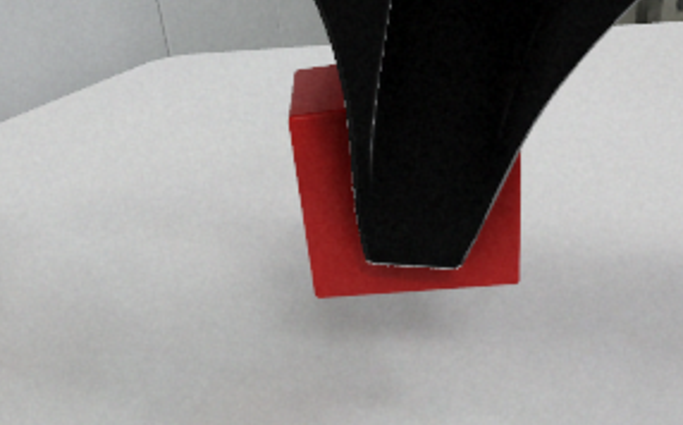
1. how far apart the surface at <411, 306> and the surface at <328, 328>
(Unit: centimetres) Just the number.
3.1
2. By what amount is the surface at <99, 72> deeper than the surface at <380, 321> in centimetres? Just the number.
42.6
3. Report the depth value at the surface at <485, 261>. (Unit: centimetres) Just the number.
13.2
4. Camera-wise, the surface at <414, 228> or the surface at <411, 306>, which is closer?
surface at <414, 228>
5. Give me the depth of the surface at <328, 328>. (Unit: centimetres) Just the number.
19.1
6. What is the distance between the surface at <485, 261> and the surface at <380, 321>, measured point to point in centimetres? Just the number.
6.9
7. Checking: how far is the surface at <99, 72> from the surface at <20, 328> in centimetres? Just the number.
51.0
